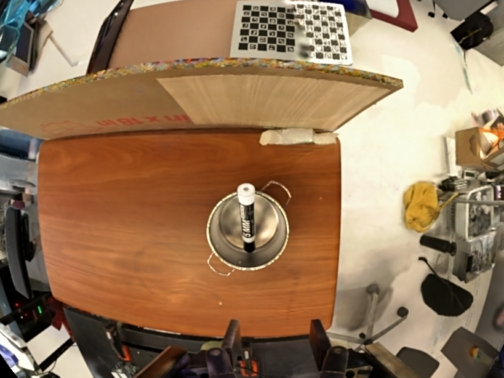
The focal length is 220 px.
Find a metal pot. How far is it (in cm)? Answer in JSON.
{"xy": [224, 242], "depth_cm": 30.3}
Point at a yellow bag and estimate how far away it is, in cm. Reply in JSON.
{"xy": [420, 212], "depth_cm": 104.7}
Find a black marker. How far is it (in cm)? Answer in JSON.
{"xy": [246, 222], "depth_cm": 25.7}
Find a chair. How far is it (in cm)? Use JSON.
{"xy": [403, 313], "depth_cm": 108.3}
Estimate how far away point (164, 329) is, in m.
0.30
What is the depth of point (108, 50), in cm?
41.3
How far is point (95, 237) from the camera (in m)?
0.29
